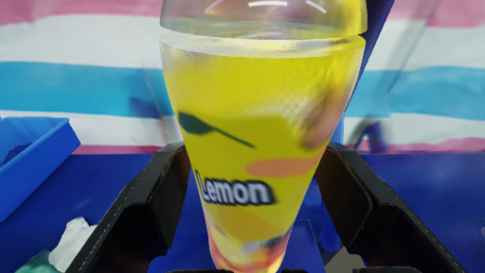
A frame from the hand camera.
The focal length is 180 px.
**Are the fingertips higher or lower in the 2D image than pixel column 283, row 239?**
higher

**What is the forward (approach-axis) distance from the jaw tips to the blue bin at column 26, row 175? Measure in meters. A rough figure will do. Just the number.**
0.08

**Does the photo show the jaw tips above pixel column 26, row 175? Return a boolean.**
true

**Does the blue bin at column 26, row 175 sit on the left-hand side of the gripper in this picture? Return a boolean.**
true

